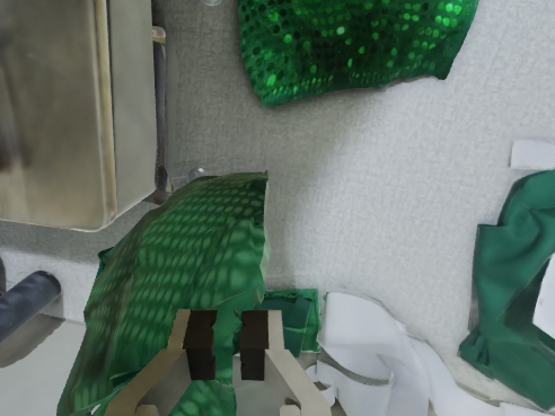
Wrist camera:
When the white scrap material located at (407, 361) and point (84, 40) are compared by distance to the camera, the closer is point (84, 40).
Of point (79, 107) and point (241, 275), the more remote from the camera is point (79, 107).
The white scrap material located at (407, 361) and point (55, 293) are 45 centimeters apart.
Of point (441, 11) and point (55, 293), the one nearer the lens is point (441, 11).
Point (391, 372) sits 36 centimeters from the camera.
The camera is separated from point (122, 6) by 20 centimeters.
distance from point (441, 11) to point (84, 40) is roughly 27 centimeters
